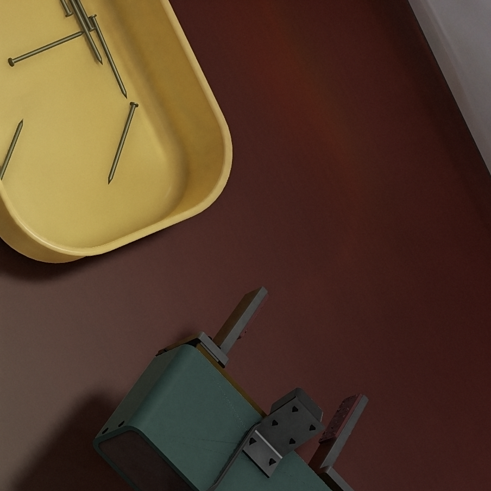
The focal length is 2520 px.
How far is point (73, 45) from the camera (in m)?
1.660
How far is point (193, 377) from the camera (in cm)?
149.1
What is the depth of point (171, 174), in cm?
166.6
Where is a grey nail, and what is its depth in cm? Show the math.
Pixel: (128, 122)
Edges: (112, 179), (134, 102)
Size in the image = sqrt((134 - 112)**2 + (179 - 102)**2) = 80 px
Physical size ~ 5.5 cm
Depth = focal length * physical size / size in the image = 2520 * 5.5 / 80 = 173.2 cm
